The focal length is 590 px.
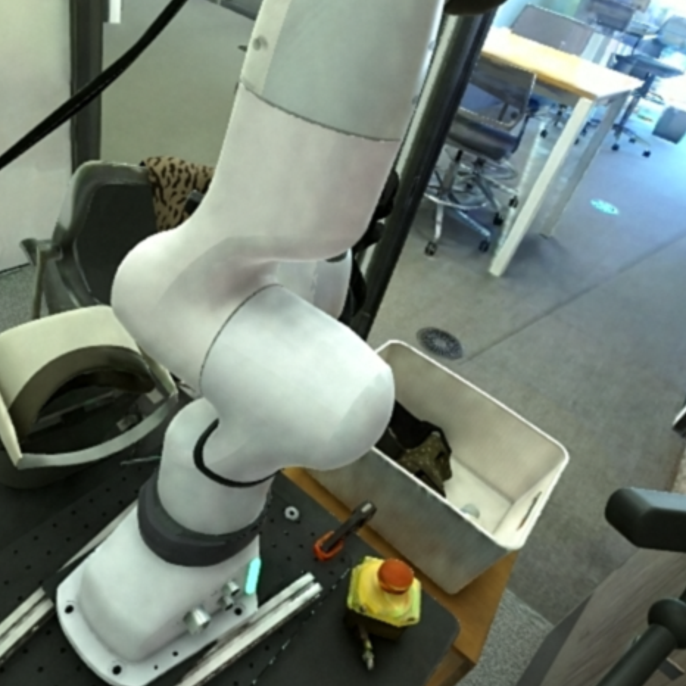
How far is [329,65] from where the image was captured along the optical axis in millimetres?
311

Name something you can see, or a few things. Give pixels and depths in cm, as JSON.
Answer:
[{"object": "emergency stop button", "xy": [382, 593], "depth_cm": 67.6}, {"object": "headset", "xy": [40, 368], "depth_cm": 60.6}]

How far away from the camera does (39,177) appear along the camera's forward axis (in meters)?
2.166

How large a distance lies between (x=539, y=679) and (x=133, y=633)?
1.151m

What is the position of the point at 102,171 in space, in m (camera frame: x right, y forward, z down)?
(-0.314, 0.737, -0.223)

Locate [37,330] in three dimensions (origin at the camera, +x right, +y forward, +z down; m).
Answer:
(-0.337, 0.620, -0.014)

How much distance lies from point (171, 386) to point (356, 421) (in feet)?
1.217

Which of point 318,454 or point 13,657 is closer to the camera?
point 318,454

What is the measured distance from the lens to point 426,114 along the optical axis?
1347 mm

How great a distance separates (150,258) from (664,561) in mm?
1135

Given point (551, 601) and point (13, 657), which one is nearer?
point (13, 657)

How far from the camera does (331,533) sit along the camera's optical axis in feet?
2.554

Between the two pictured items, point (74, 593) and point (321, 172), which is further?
point (74, 593)

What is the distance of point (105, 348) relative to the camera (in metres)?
0.658

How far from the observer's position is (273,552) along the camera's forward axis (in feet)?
2.432

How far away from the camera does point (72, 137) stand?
218.0cm

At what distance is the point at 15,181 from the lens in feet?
6.880

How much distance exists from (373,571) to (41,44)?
80.99 inches
